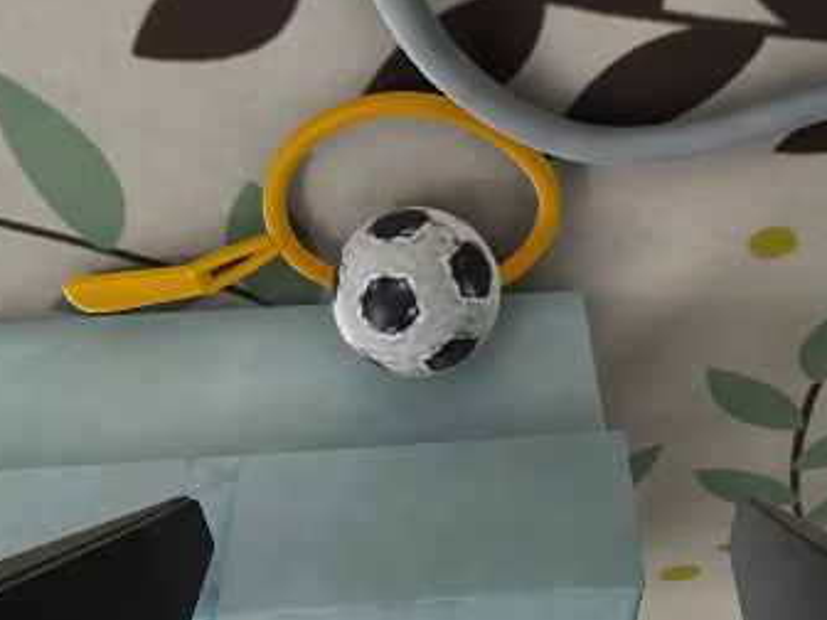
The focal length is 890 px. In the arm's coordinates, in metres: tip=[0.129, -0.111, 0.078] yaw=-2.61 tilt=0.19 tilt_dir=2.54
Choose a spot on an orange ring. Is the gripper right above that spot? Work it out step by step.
Orange ring: pixel (134, 291)
Where the gripper would land: (457, 155)
Offset right in the image ≈ -0.071 m
Offset up in the image ≈ -0.029 m
Image right, in the arm's axes = (cos(yaw), sin(yaw)) = (cos(-2.61), sin(-2.61)) = (-0.862, -0.507)
Image up, in the arm's axes = (-sin(yaw), cos(yaw)) = (0.507, -0.862)
Move = offset right · image right + offset up · image up = -0.071 · (-0.862, -0.507) + (-0.029) · (0.507, -0.862) = (0.046, 0.061) m
Target = tip + move = (0.129, -0.111) + (0.046, 0.061) = (0.175, -0.050) m
Length of the move = √(0.046² + 0.061²) = 0.076 m
Lined up (within 0.02 m)? 0.076 ≥ 0.02, so no
